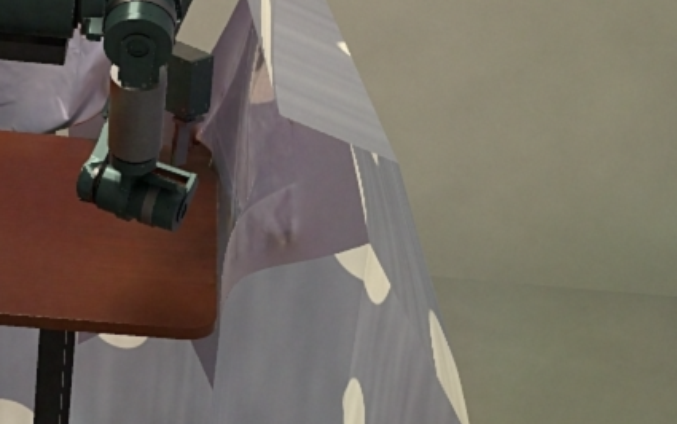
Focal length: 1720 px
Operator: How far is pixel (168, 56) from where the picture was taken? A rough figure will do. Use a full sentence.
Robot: From where the picture was taken, pixel (168, 56) is about 6 feet away.
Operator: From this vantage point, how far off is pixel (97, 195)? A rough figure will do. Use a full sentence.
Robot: From the look of it, pixel (97, 195) is 7 feet from the camera.
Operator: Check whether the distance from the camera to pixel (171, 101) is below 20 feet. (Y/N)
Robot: Y
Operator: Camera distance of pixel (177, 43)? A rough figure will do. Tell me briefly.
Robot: Along the camera's viewing axis, pixel (177, 43) is 8 feet out.
